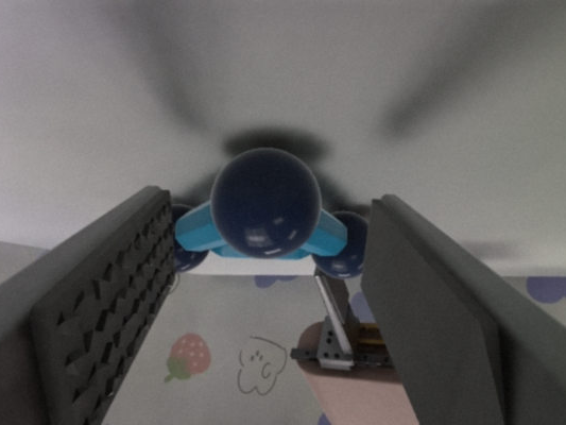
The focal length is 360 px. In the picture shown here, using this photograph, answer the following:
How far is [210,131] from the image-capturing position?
102mm

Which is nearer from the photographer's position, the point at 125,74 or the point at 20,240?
the point at 125,74

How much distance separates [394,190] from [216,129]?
84 mm

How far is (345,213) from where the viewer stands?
6.90 inches

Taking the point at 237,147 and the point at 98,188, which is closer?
the point at 237,147

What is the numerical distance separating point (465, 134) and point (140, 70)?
0.086 metres

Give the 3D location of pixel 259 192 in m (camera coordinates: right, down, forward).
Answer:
(-0.006, -0.005, 0.093)

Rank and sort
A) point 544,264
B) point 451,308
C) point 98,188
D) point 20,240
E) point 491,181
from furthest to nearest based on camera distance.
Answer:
point 544,264 > point 20,240 > point 98,188 > point 491,181 > point 451,308

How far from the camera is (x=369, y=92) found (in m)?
0.082

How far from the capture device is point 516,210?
0.176 meters

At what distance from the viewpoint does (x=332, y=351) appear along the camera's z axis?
265 millimetres

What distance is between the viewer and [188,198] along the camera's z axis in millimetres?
168

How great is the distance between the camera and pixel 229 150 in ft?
0.375

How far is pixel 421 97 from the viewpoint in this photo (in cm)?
8.3

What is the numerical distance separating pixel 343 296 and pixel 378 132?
0.532ft

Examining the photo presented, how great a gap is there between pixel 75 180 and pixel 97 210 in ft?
0.181

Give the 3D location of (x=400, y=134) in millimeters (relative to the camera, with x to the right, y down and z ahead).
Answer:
(33, -22, 101)
